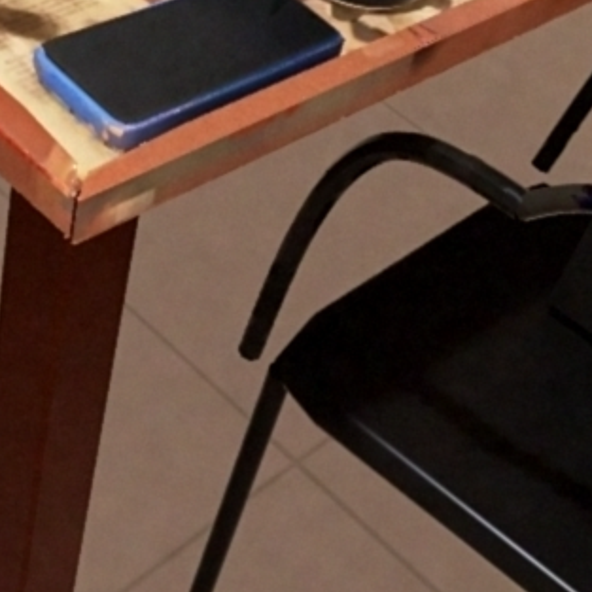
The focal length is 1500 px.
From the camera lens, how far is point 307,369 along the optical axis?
3.237 feet

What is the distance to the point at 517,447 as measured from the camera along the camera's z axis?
0.973 m

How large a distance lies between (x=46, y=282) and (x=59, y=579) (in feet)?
0.880

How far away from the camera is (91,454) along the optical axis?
0.876 m

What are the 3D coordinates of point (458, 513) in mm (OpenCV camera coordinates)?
(100, 132, 934)

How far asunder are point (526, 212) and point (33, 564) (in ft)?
1.193

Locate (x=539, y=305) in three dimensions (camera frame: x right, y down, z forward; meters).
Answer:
(0.174, 0.007, 1.071)

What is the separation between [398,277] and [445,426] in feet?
0.438

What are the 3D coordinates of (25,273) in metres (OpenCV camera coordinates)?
(-0.135, -0.012, 0.760)

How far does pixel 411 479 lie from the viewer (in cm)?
94.8

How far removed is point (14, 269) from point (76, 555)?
24.7cm

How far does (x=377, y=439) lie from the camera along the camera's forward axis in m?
0.958

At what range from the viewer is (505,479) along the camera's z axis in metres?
0.953

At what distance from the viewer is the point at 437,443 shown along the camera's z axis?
3.159ft

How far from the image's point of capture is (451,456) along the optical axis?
3.141 feet

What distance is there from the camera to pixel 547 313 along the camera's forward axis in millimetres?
1067
